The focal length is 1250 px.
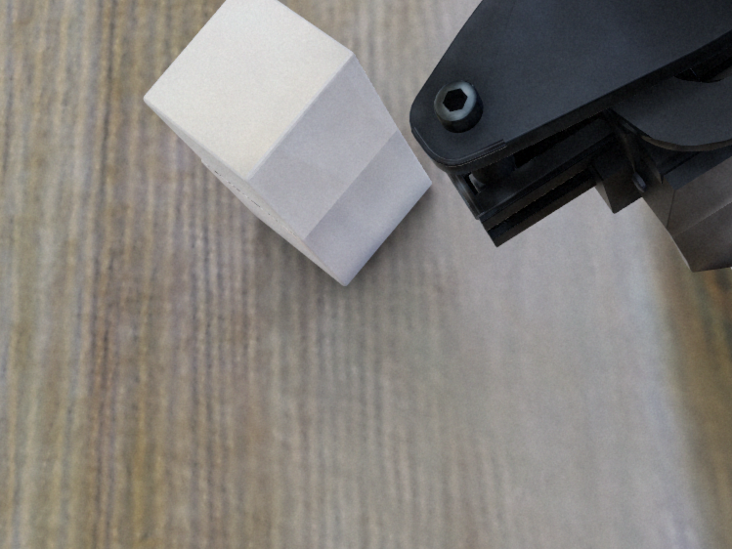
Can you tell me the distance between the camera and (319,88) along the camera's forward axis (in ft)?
0.709

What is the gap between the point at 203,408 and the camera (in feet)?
0.884

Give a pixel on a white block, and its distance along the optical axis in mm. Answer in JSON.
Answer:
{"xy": [274, 64], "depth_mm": 221}

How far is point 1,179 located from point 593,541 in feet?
0.552

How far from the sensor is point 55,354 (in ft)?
0.937

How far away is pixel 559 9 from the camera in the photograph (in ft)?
0.464

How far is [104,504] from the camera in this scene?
0.269 m

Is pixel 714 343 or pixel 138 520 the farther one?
pixel 138 520

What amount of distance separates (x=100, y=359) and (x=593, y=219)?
114 mm

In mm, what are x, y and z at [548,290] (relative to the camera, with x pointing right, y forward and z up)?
(37, 255, -3)

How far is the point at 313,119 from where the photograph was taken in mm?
219

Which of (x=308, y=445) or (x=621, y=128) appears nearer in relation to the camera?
(x=621, y=128)

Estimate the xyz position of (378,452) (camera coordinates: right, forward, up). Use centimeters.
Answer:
(0.3, 25.4, -3.6)

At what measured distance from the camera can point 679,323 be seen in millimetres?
244

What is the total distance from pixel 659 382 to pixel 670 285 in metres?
0.020

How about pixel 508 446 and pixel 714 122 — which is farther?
pixel 508 446

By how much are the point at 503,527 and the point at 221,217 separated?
96 millimetres

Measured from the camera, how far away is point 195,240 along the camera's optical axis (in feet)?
0.933
